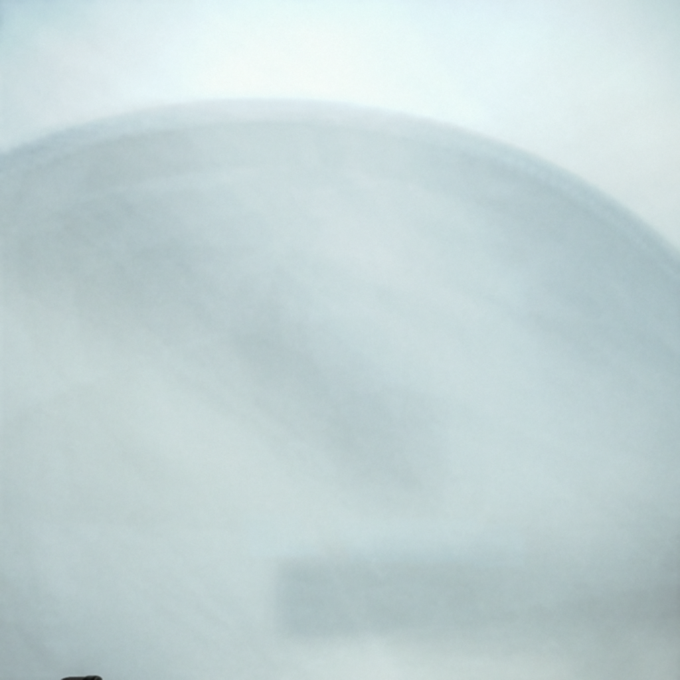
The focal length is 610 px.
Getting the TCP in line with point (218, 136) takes 2.4 cm to the left and 8.5 cm up.
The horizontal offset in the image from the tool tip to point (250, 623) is 2.5 cm to the left.
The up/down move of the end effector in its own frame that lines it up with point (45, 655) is 1.4 cm down.
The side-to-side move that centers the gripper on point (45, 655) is 6.7 cm to the left.
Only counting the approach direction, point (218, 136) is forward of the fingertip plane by 0.9 cm.
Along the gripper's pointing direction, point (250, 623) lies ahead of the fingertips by 0.9 cm.
